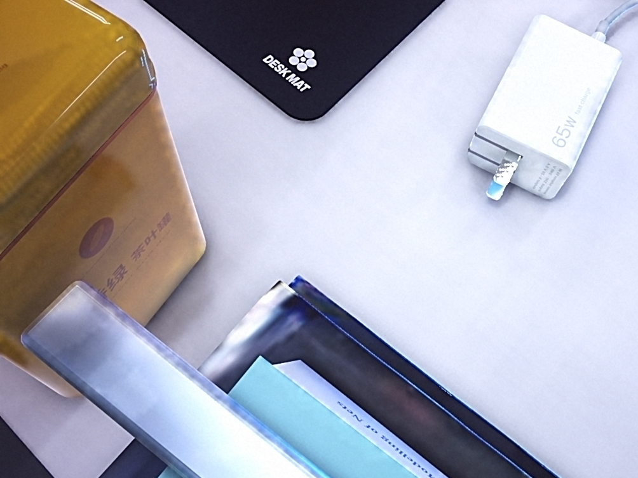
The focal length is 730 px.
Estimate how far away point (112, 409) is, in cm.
18.1
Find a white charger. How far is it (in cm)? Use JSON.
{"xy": [523, 116], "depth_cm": 30.4}
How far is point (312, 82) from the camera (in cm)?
33.0
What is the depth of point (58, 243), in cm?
19.7
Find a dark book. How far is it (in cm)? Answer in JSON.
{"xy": [474, 468], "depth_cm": 23.9}
